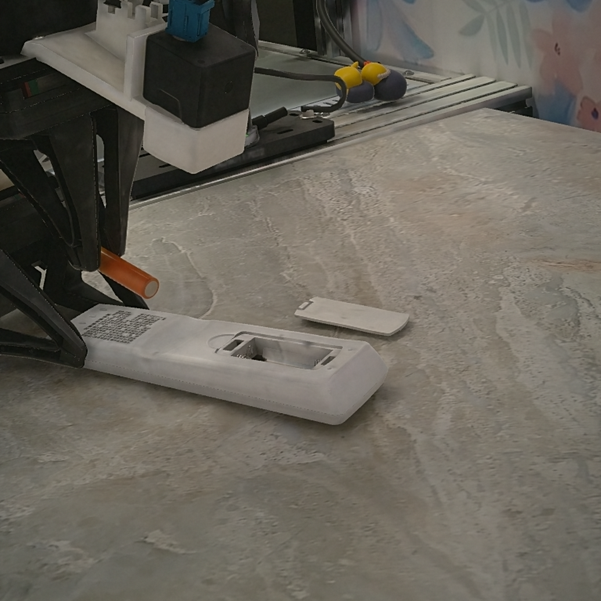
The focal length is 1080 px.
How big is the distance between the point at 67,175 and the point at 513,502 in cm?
22.6

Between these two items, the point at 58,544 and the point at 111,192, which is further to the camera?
the point at 111,192

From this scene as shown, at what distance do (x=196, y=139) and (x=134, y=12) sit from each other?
0.200 feet

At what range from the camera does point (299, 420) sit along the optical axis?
50.2cm

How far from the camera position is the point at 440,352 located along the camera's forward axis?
0.549 metres

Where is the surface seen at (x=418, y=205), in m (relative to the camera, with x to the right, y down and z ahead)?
(0.081, -0.066, 0.748)

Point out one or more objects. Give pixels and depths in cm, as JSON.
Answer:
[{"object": "orange battery", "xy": [118, 271], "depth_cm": 49.0}, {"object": "white remote control", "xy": [149, 347], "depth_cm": 54.6}]

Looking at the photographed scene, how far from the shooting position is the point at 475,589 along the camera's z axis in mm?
384

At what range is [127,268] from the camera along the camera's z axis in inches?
19.26

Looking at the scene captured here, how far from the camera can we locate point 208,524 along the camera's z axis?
0.435m

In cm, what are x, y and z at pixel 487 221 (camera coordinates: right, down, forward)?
(12.2, -5.2, 70.9)

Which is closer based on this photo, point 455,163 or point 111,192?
point 111,192

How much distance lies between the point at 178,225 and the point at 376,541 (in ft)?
1.281

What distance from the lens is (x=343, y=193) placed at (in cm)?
78.7

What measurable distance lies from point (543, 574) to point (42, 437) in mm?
245

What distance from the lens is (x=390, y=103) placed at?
1006mm

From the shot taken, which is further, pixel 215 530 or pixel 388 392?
pixel 388 392

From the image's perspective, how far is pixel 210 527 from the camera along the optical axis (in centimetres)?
43.4
